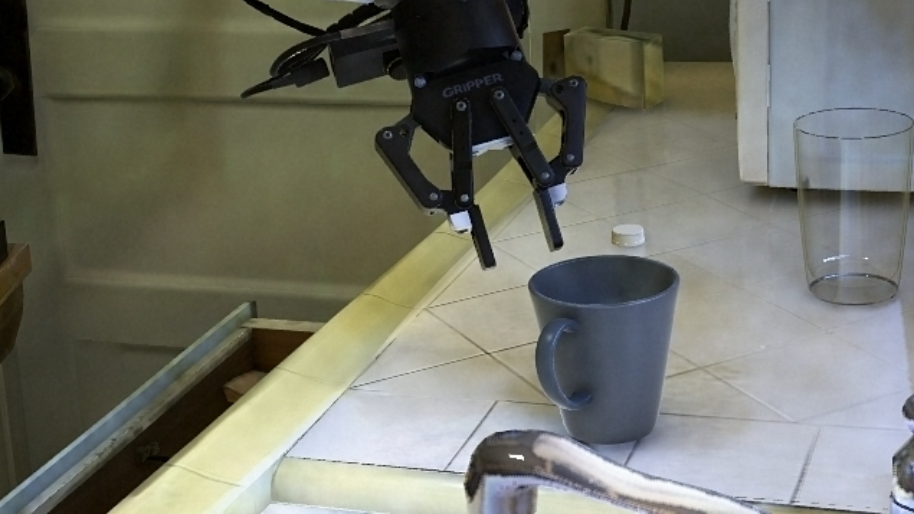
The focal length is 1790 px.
Operator: Actual length of the clear drinking glass, please. Measure in metres. Just the number.
Robot: 0.15
Operator: Camera distance of the small beige box? Measure in metres. Just the number.
Robot: 1.87
Operator: With the gripper opened to 0.03 m, will the clear drinking glass fit between the fingers?
Robot: No
Operator: What distance is the clear drinking glass from the camera at? Measure in metres. Just the number.
Robot: 1.27
Operator: Please report the distance between the lens and the grey mug at (625, 311). Measure in metres. Just the number.
Robot: 1.06
